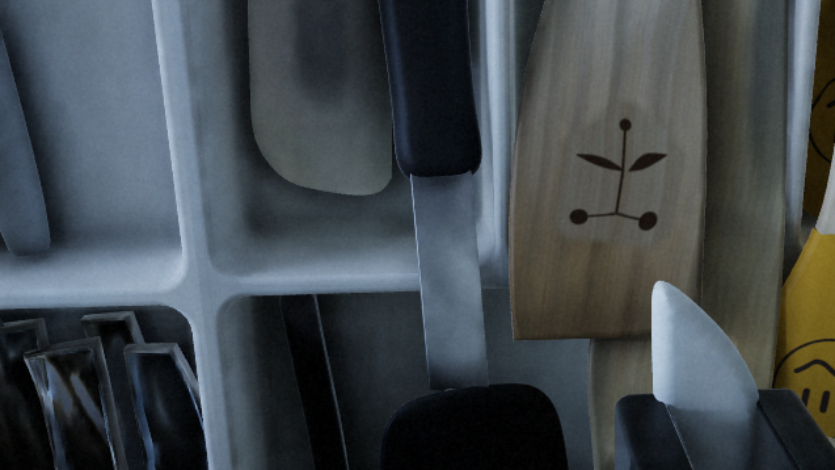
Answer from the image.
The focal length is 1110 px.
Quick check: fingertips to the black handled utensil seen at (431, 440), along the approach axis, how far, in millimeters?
172
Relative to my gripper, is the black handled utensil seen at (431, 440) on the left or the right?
left
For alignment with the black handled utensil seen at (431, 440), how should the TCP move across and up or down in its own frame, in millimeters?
49 to the left / 77 down
